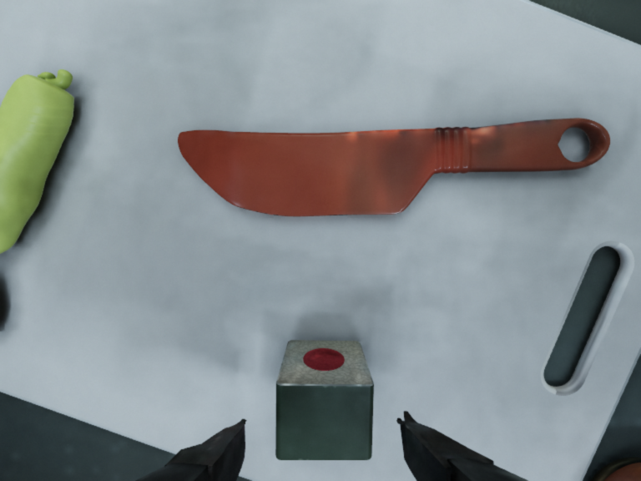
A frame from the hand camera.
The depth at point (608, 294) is 5.2 inches.
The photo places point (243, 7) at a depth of 4.7 inches.
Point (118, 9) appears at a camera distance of 4.7 inches.
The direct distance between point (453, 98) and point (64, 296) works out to 8.6 inches.
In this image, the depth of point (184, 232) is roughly 4.9 inches.
